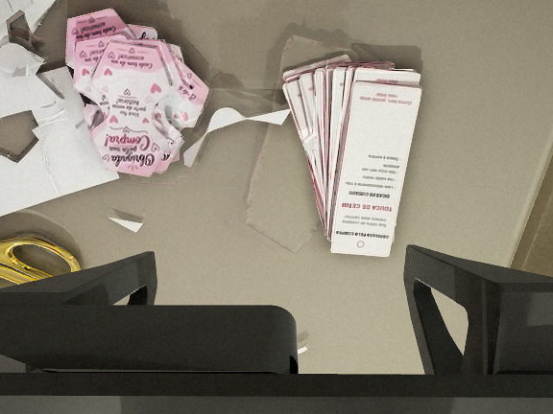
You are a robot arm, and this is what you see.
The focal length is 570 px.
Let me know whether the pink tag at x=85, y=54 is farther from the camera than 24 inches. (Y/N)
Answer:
N
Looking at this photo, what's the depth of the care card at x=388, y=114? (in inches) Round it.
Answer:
14 inches
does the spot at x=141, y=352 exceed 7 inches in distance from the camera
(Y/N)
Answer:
N
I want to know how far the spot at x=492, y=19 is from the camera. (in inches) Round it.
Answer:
14 inches
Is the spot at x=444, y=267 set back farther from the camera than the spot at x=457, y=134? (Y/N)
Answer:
N
